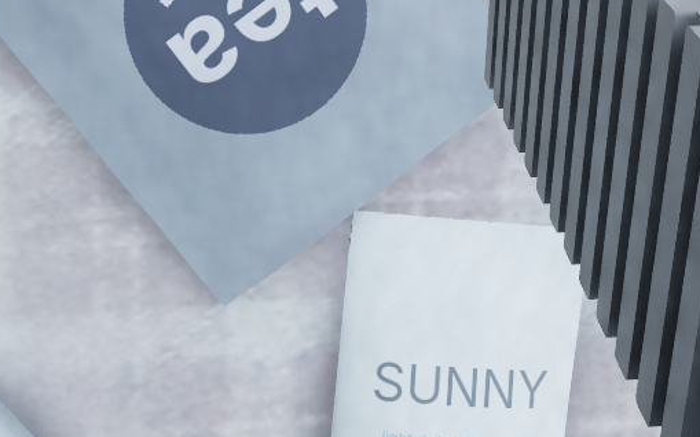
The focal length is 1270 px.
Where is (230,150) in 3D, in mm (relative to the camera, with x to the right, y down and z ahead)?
(-20, -11, 207)

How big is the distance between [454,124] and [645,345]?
15.1 cm

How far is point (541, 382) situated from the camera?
0.748 feet

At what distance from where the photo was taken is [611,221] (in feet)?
0.241

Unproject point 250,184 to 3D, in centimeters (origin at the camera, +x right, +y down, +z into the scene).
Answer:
(-1.6, -0.6, 21.0)

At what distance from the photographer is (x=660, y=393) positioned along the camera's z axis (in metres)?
0.067

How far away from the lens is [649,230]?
0.067 metres

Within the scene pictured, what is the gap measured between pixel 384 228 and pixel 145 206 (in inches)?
1.63

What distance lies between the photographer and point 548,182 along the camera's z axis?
89 mm

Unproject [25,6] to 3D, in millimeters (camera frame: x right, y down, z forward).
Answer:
(-51, -33, 197)

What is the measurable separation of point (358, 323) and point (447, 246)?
2.1 cm

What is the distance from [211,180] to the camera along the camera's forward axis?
0.685ft

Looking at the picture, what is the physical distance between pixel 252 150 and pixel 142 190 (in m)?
0.019

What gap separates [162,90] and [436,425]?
75mm

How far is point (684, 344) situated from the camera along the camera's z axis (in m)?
0.062

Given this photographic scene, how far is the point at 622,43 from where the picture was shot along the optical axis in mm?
71

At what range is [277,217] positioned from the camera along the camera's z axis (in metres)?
0.213
